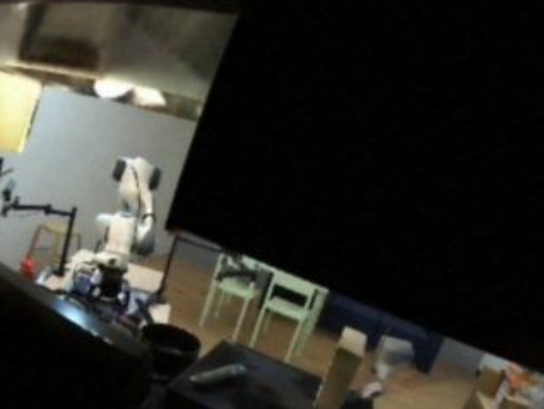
### Compute the norm of the vector from the surface at <370, 296> to the surface at <496, 223>. A rough figure will do.
approx. 0.21 meters

### For this image, determine the depth of the surface at <230, 194>. A rough figure will do.
approx. 0.63 meters

### What's the camera depth reading for the surface at <496, 303>? A rough figure will do.
approx. 0.52 meters

### Range to the surface at <370, 296>? A rough figure will do.
approx. 0.57 meters

### Check whether the distance from the camera to the surface at <490, 343> is below 0.82 meters.
yes

### Please give distance of the surface at <496, 303> from the surface at <490, 343>. A rough figure will do.
approx. 0.06 meters

### For this image, determine the depth of the surface at <76, 360>. A rough figure will do.
approx. 0.73 meters

### Compute the depth of the surface at <337, 178> in camera coordinates. A rough figure will do.
approx. 0.59 meters

